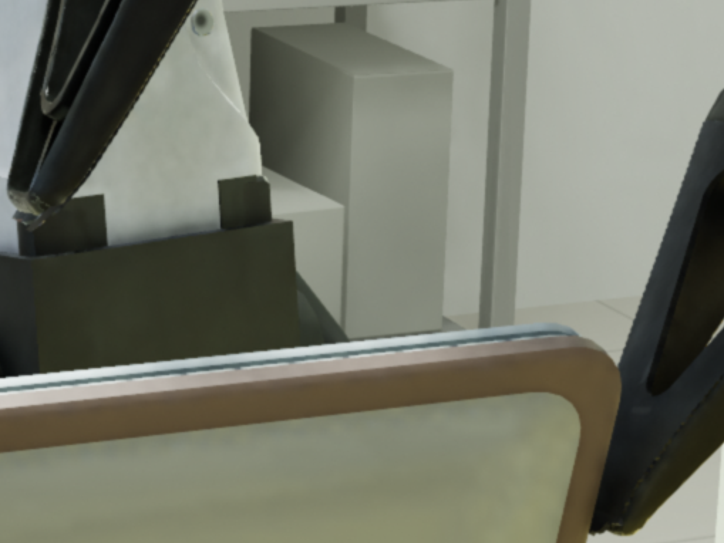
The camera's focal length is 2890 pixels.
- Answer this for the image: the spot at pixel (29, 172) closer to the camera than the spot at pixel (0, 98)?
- Yes.
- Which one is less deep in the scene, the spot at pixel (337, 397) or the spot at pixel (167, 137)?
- The spot at pixel (337, 397).
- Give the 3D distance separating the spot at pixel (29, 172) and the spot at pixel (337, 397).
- ~2.0 inches.
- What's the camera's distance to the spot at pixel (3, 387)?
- ~14.4 inches.
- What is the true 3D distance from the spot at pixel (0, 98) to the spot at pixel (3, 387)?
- ~9.8 inches.
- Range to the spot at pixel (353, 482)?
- ~15.2 inches.
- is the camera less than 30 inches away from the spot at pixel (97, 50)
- Yes.
